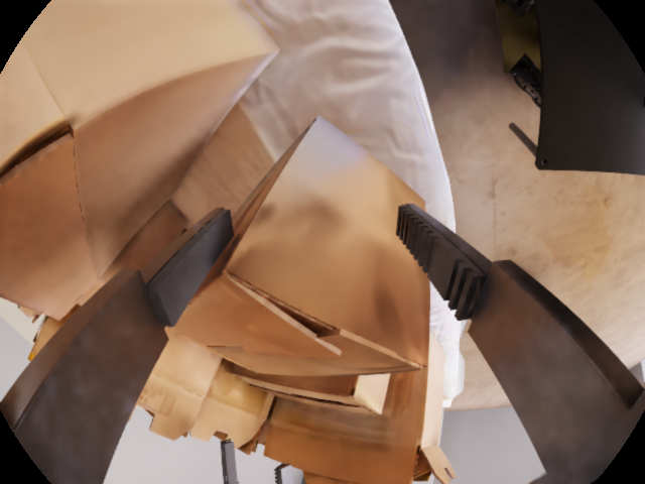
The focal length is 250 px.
Q1. Quick one: the spot at 153,225 nearer the lens than the spot at 565,168? Answer yes or no.
A1. Yes

Q2. The spot at 325,291 and the spot at 155,248: how much farther off is the second one? Report lengths in centimetres.
A2. Approx. 13.3 cm

Q3. Does the spot at 269,348 lie beyond 6 cm of the camera? Answer yes or no.
A3. Yes

Q4. Tell me the distance between the camera and the spot at 503,252. Report lengths in centimetres.
A4. Approx. 92.6 cm

Q5. Give me the depth of the spot at 370,284. Report lengths in centimetres.
A5. Approx. 9.8 cm

Q6. what's the real distance the spot at 153,225 to the spot at 370,284
Report lengths in centimetres.
A6. Approx. 23.1 cm

